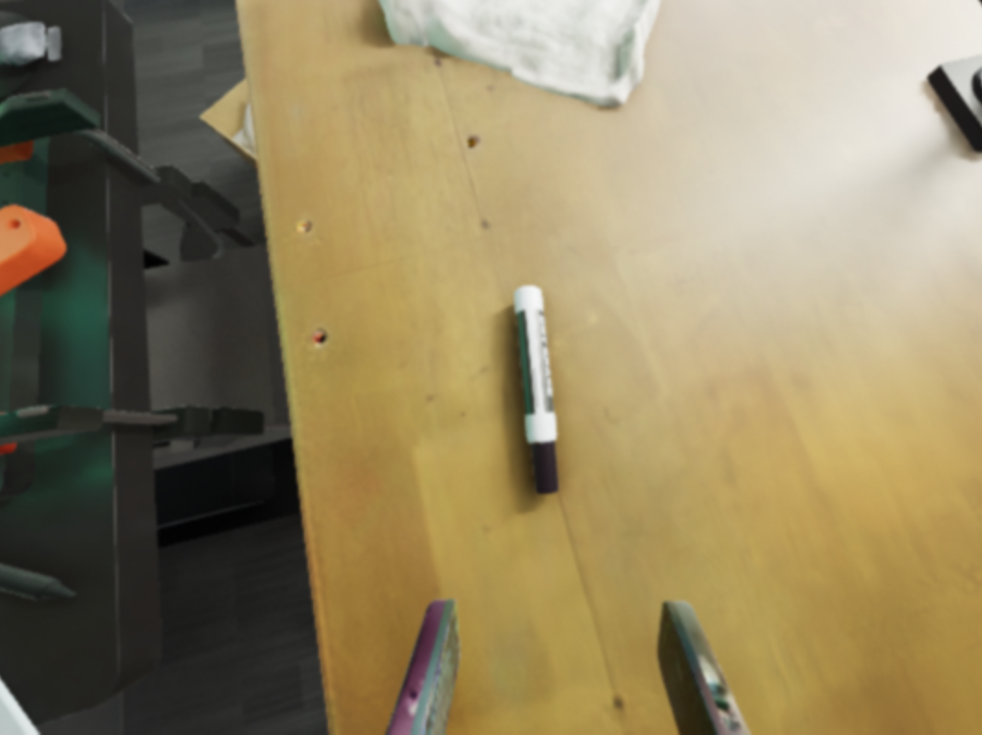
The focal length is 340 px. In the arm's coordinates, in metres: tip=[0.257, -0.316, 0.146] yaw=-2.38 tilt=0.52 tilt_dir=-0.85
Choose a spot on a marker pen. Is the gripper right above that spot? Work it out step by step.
Marker pen: at (540, 384)
Spot straight below the gripper: (547, 523)
Error right in the image ~ -0.004 m
Error up in the image ~ 0.077 m
Image right, in the arm's axes = (cos(yaw), sin(yaw)) = (cos(-2.38), sin(-2.38)) = (-0.724, -0.690)
Image up, in the arm's axes = (-sin(yaw), cos(yaw)) = (0.690, -0.724)
Move = error right * image right + error up * image up = -0.004 * (-0.724, -0.690) + 0.077 * (0.690, -0.724) = (0.056, -0.053) m
Goal = tip + move = (0.257, -0.316) + (0.056, -0.053) = (0.313, -0.369) m
Length of the move = sqrt(0.056**2 + (-0.053)**2) = 0.077 m
Lined up (within 0.02 m)? 0.077 >= 0.02, so no
